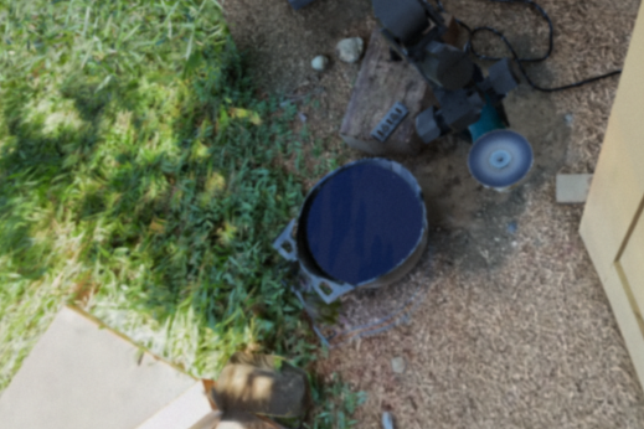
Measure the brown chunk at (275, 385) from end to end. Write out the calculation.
Real span ≈ 16.3 cm
Edges: (217, 379), (311, 389)
Apparent span = √((311 − 217)² + (389 − 379)²) = 95 px
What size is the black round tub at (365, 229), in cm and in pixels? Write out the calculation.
Real span ≈ 25.3 cm
Edges: (309, 277), (414, 177)
Apparent span = √((414 − 309)² + (277 − 177)²) = 145 px
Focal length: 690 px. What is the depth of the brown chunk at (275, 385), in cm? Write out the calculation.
Distance = focal length × real span / apparent span = 690 × 16.3 / 95 = 118.4 cm
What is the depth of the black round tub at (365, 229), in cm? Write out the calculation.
Distance = focal length × real span / apparent span = 690 × 25.3 / 145 = 120.4 cm
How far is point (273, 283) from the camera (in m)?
1.241
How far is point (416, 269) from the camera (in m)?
1.233
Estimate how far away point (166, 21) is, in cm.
157.5
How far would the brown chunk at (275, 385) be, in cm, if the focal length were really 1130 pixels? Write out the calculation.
Distance = focal length × real span / apparent span = 1130 × 16.3 / 95 = 193.9 cm
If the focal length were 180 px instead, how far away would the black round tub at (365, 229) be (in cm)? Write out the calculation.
Distance = focal length × real span / apparent span = 180 × 25.3 / 145 = 31.4 cm
